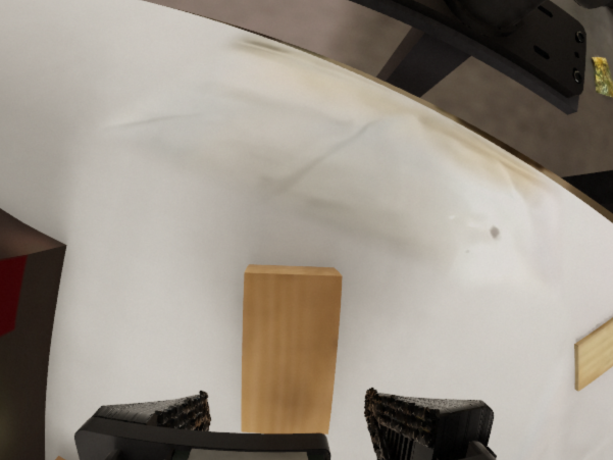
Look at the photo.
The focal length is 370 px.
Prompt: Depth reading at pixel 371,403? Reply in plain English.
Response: The camera is 16.1cm from pixel 371,403.

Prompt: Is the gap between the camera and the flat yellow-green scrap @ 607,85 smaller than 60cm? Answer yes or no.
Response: No

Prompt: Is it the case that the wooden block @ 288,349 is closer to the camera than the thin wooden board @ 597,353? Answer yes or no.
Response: Yes

